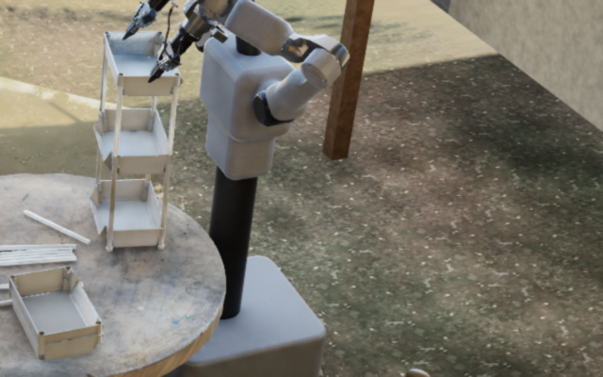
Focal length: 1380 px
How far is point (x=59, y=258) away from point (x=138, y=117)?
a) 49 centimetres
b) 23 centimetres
a) 49 centimetres
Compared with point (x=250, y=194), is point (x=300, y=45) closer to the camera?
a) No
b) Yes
b) Yes
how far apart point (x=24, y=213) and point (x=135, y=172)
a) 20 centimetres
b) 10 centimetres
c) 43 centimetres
c) 43 centimetres
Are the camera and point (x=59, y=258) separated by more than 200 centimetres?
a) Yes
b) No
a) Yes
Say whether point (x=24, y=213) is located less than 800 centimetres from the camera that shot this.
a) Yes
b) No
a) Yes
